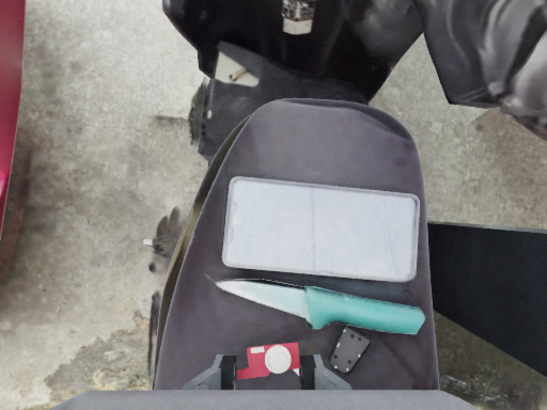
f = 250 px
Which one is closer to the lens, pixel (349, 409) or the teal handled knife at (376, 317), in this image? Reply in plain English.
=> Pixel (349, 409) is in front.
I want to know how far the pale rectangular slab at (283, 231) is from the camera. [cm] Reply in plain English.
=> Close to 20.9 centimetres.
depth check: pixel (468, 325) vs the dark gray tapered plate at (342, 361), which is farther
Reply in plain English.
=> Pixel (468, 325) is more distant.
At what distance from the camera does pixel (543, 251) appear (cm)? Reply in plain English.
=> Roughly 25.1 centimetres from the viewpoint.
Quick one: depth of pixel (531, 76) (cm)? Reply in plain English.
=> That's 18.3 centimetres.
